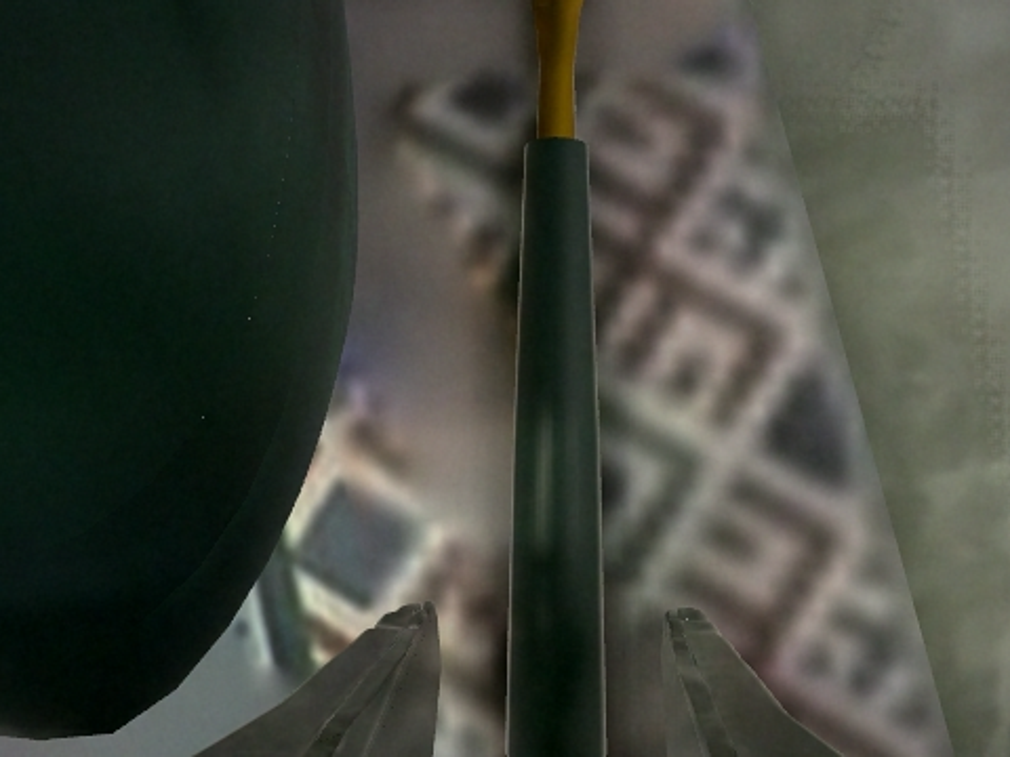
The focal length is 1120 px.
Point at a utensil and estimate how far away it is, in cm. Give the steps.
Location: (558, 465)
Opposite edges: (515, 378), (597, 378)
Apparent size = 597 - 515 = 82 px
Actual size ≈ 1.2 cm
Depth = focal length · actual size / apparent size = 1120 · 1.2 / 82 = 16.4 cm
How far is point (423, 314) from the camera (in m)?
0.166
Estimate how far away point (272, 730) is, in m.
0.098
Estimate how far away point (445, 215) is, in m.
0.168
